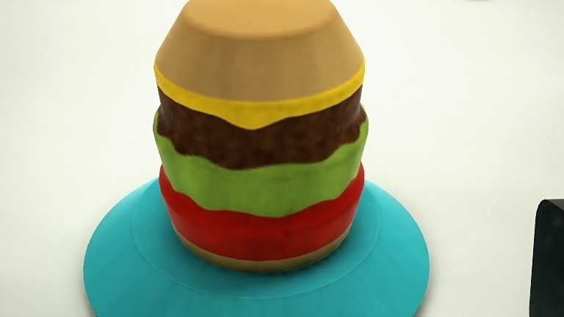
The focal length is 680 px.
In the photo, the point at (396, 155) is found to the right of the gripper.
The lateral shift required before the jaws line up with the toy burger is 0.8 centimetres to the left.
The horizontal offset in the image from the tool tip to the point at (513, 227) is 7.4 centimetres to the right.
The forward distance from the fingertips along the tool axis to the toy burger is 3.0 centimetres.
Laterally, the point at (158, 234) lies away from the gripper tips by 2.8 centimetres to the left.
